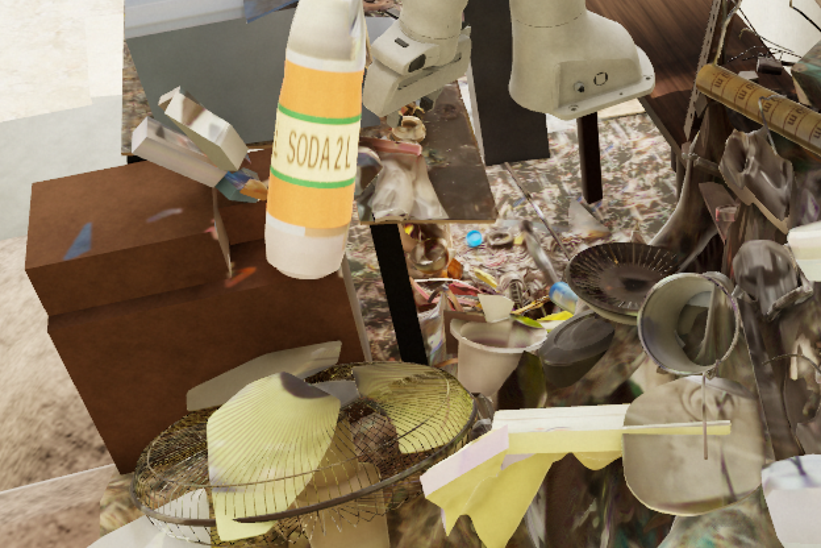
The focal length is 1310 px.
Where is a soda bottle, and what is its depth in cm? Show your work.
Position in the image: (329, 5)
Edge pixels: (276, 117), (360, 125)
Size in pixels = √((360 − 276)² + (125 − 117)²) = 84 px
True size ≈ 10.8 cm
Depth = focal length × true size ÷ size in pixels = 1310 × 10.8 ÷ 84 = 168.4 cm
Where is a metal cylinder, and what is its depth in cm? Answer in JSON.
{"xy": [687, 293], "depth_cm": 172.7}
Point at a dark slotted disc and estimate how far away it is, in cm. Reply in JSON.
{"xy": [601, 269], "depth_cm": 189.3}
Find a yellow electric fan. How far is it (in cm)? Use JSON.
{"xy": [276, 448], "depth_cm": 160.7}
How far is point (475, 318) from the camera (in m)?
1.997
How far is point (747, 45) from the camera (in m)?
2.210
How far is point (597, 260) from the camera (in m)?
1.904
